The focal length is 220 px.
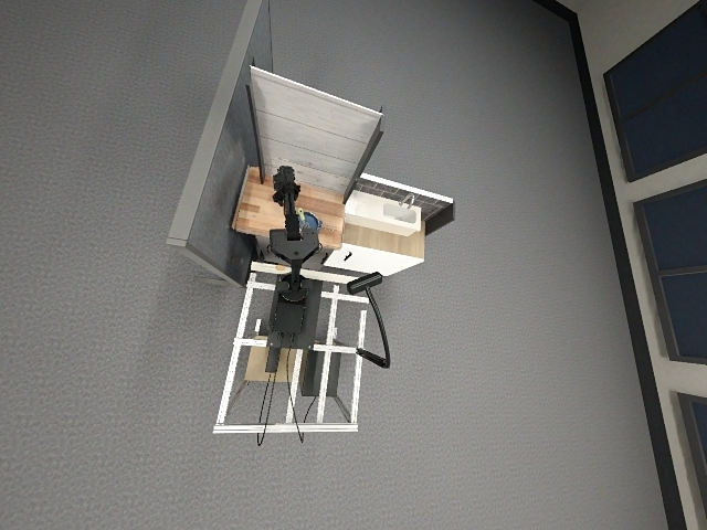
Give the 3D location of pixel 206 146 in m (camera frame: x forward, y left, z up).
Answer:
(0.624, 0.410, 0.330)

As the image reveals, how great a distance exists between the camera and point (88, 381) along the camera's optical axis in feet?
3.48

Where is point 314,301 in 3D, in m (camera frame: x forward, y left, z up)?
(0.838, 0.146, -0.138)

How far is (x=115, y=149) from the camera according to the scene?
1303mm

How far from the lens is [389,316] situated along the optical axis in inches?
61.31

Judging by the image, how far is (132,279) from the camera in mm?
1193

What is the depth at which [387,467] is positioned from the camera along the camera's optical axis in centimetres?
134.6

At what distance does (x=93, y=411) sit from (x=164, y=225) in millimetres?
948

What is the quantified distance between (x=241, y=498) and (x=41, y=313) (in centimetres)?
132.1

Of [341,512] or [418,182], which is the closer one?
[341,512]

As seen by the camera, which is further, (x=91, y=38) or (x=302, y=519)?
(x=91, y=38)

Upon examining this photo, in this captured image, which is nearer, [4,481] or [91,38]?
[4,481]

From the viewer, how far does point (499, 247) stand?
6.522 feet

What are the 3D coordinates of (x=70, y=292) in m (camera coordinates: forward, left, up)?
(1.112, 1.405, -0.134)

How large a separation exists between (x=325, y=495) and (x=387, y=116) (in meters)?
2.69

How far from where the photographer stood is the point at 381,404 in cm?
141.5

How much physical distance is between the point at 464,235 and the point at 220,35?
95.30 inches

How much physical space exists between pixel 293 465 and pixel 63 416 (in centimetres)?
108.2

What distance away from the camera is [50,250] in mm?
1125

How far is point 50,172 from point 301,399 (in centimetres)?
182.5

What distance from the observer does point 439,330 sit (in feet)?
5.39
